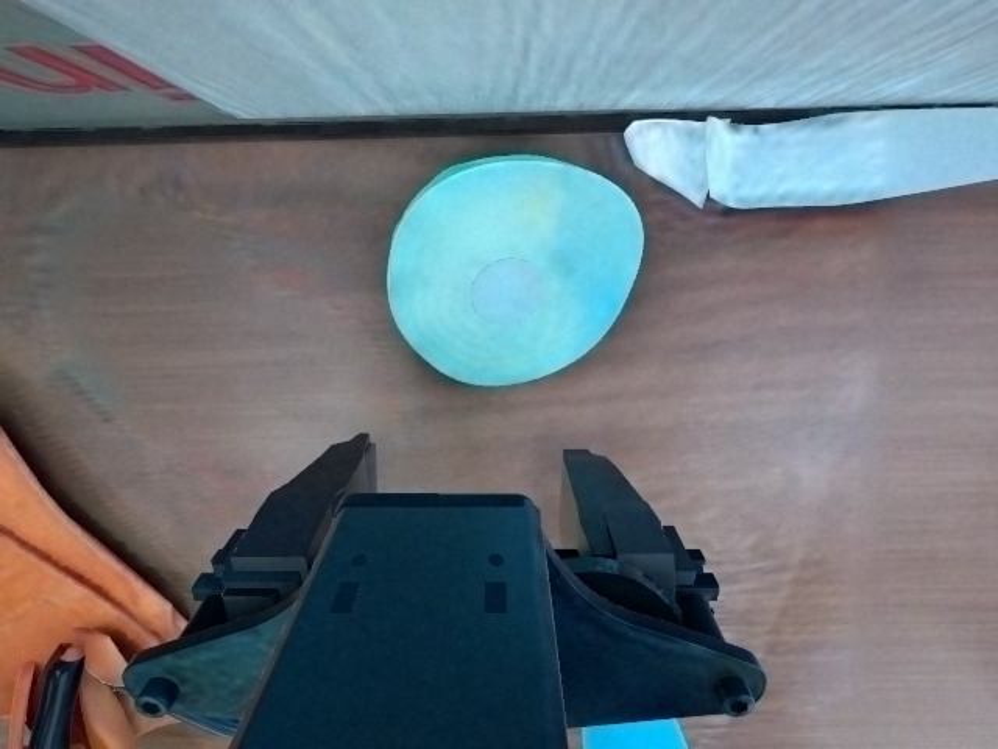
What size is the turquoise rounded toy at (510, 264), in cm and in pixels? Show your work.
True size ≈ 5.9 cm
Endpoints: (471, 383), (547, 157)
Apparent size = √((547 - 471)² + (383 - 157)²) = 238 px
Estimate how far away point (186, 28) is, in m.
0.08
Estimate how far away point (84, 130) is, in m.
0.14
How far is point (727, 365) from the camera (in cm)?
15.8
